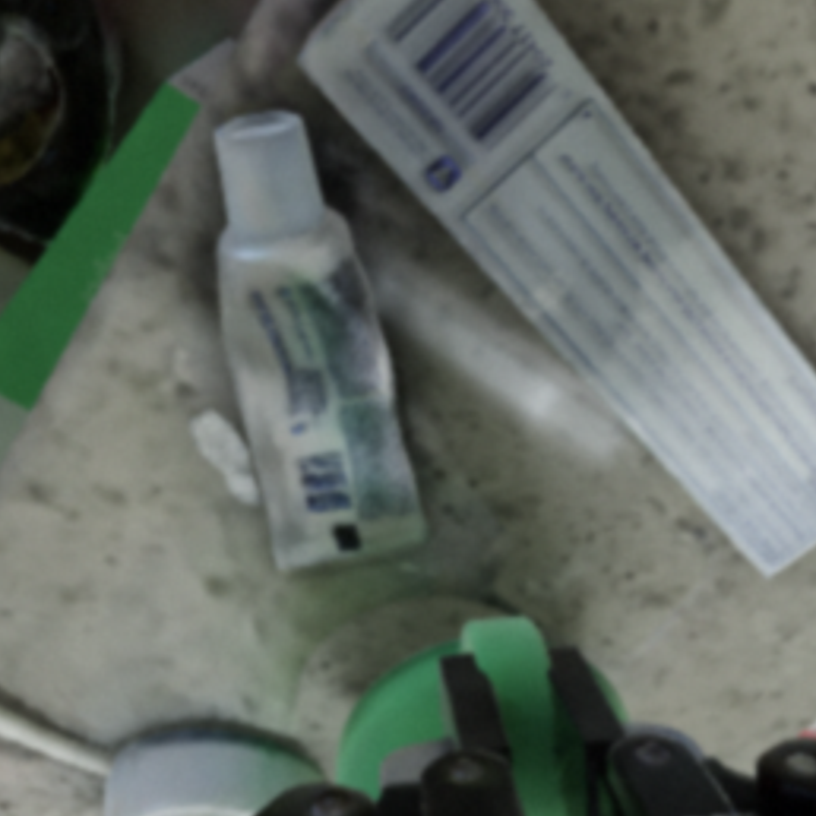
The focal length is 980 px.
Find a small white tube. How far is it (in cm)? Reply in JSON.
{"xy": [327, 368], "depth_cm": 20.2}
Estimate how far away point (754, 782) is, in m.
0.13
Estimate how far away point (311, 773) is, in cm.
26.9
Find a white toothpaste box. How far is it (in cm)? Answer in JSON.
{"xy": [469, 105], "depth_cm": 16.2}
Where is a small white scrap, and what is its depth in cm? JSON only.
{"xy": [216, 450], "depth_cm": 22.2}
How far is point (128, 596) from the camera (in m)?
0.24
